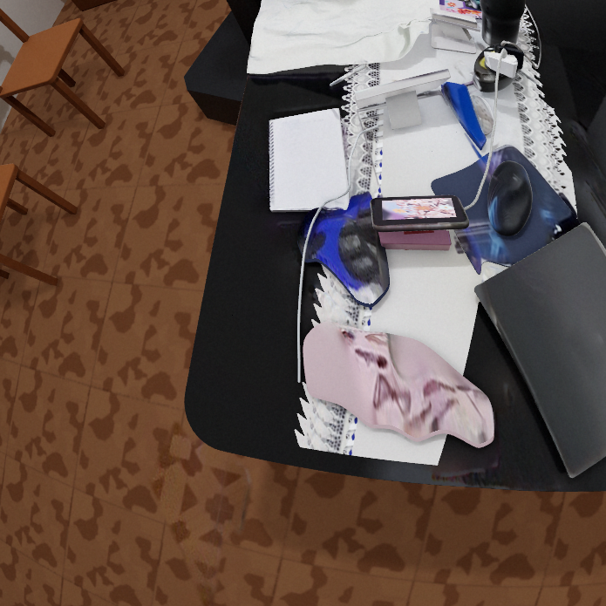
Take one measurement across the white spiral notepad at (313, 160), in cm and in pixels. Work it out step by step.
Physical size ≈ 15.3 cm
Edges: (266, 166), (345, 157)
Size in the image = √((345 - 266)² + (166 - 157)²) = 80 px
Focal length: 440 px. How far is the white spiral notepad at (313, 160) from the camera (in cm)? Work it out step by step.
Distance from the camera = focal length · physical size / size in the image = 440 · 15.3 / 80 = 84.2 cm
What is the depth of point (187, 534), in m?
1.373
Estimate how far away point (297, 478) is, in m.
1.322
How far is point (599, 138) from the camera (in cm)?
61.6
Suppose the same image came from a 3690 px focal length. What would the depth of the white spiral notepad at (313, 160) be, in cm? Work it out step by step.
Distance from the camera = focal length · physical size / size in the image = 3690 · 15.3 / 80 = 705.7 cm
